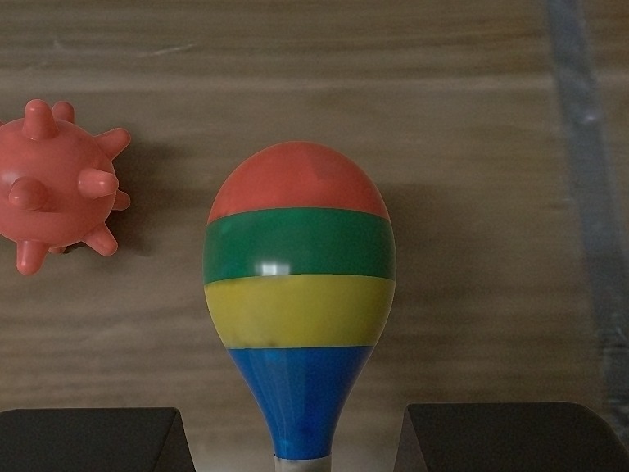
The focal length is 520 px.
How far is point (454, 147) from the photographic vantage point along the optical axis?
241mm

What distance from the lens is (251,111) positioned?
0.25m

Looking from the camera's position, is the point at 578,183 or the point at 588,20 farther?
the point at 588,20

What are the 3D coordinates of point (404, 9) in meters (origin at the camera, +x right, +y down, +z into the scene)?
(0.045, -0.114, 0.263)

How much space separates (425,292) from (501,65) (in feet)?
0.39

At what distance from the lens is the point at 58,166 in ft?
0.60

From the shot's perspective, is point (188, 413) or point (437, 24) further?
point (437, 24)

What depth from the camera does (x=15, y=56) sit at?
25.8 cm

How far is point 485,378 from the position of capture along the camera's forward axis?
0.691ft

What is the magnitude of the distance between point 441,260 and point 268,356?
0.12 m

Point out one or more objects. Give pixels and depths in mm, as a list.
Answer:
- multicoloured maraca (278,240): 128 mm
- red spiky ball (79,189): 188 mm

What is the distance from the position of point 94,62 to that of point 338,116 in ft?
0.41

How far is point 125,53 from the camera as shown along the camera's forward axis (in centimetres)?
25.8

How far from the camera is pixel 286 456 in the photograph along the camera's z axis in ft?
0.46

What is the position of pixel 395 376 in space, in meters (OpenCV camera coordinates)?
(0.033, 0.057, 0.211)

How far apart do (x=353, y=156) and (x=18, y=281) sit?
0.16 m

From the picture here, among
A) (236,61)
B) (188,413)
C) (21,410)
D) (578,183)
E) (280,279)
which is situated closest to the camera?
(21,410)

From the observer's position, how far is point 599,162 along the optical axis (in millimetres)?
237
